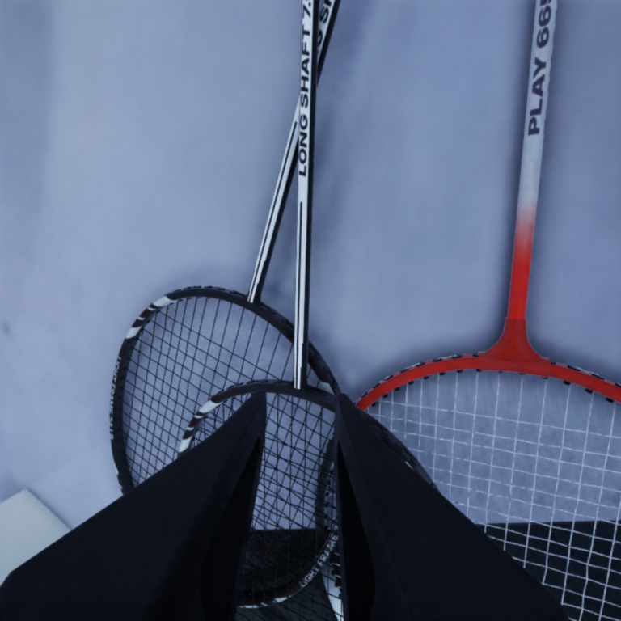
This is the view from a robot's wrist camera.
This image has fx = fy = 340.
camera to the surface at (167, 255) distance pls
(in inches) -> It's about 9.3 in away.
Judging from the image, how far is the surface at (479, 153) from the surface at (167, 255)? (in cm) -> ~19.5 cm
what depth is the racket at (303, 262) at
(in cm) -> It's about 16.3 cm away.
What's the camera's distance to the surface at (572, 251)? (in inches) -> 5.9 in from the camera.
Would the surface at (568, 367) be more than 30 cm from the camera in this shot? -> nope
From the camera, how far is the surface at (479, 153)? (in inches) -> Approximately 6.2 in.
